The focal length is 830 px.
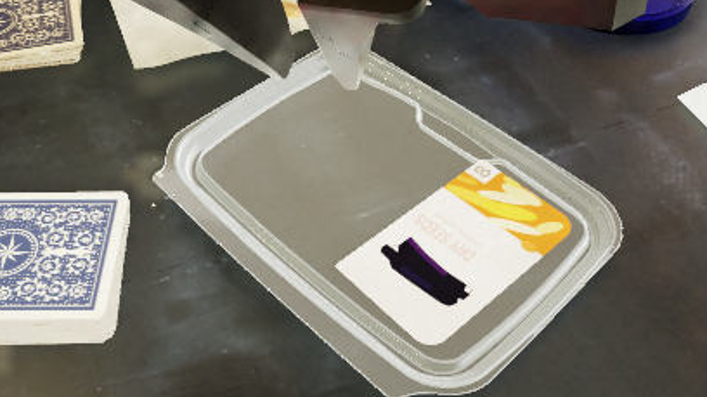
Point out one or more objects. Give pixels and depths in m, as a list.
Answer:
- clear lid (402, 184): 0.357 m

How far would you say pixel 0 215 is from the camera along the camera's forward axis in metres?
0.339

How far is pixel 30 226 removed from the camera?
1.103 ft

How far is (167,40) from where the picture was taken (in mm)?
416

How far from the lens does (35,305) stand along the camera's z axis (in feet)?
1.021

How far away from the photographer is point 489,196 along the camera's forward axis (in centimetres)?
35.3

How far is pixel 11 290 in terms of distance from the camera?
1.034 feet

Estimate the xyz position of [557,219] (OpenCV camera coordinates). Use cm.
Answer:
(8.3, 0.8, 34.7)

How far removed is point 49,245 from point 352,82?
0.156 metres

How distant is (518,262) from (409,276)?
44mm

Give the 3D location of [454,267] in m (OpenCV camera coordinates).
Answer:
(0.039, 0.027, 0.328)

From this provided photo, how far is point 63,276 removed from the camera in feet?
1.052

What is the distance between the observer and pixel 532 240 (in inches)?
13.34
